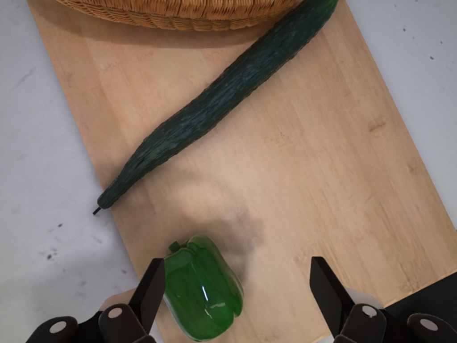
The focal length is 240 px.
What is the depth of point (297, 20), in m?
0.247
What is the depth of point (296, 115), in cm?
28.1
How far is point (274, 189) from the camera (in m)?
0.273
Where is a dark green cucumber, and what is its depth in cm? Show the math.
Position in the image: (192, 114)
Endpoints: (202, 91), (224, 117)
Span in pixels = √((224 − 202)² + (117 − 91)²) = 34 px
True span ≈ 3.5 cm
Depth = focal length × true span / span in pixels = 240 × 3.5 / 34 = 24.7 cm
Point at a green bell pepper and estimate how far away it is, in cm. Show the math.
Position in the image: (193, 291)
Endpoints: (170, 245), (227, 330)
Span in pixels = √((227 − 170)² + (330 − 245)²) = 102 px
True span ≈ 8.9 cm
Depth = focal length × true span / span in pixels = 240 × 8.9 / 102 = 20.9 cm
